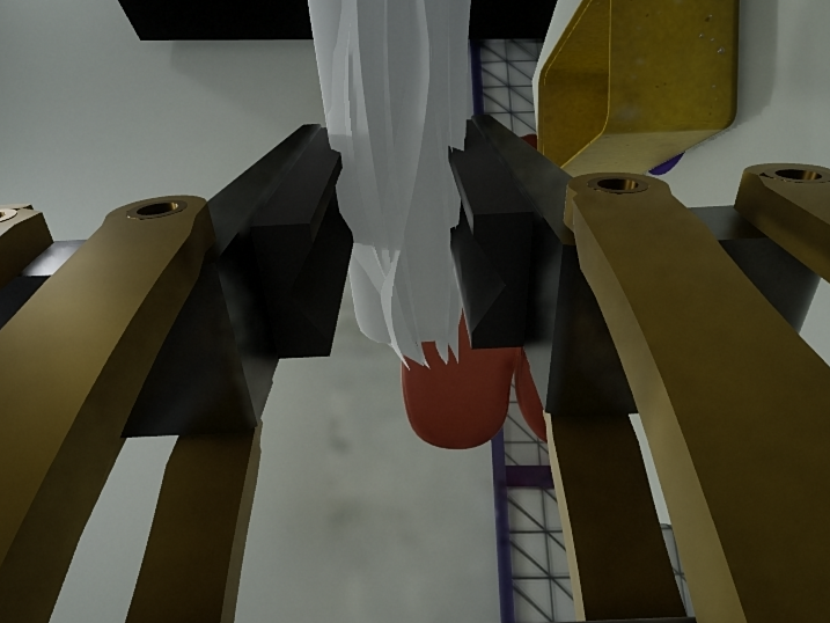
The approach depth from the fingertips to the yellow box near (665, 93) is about 29.1 cm.
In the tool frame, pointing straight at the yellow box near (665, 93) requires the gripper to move down.
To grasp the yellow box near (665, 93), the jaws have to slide right.
